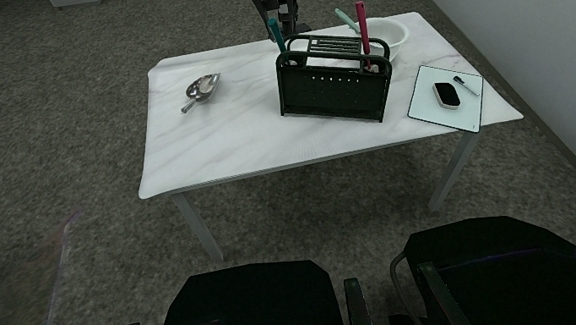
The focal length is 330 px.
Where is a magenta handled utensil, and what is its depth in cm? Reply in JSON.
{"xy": [363, 30], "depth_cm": 94.4}
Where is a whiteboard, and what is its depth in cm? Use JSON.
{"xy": [427, 109], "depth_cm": 112.0}
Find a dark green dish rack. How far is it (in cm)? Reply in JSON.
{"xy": [373, 97], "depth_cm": 103.8}
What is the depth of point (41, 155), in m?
2.083
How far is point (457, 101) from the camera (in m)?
1.103
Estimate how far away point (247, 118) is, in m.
1.162
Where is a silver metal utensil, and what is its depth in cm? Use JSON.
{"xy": [202, 91], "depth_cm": 127.2}
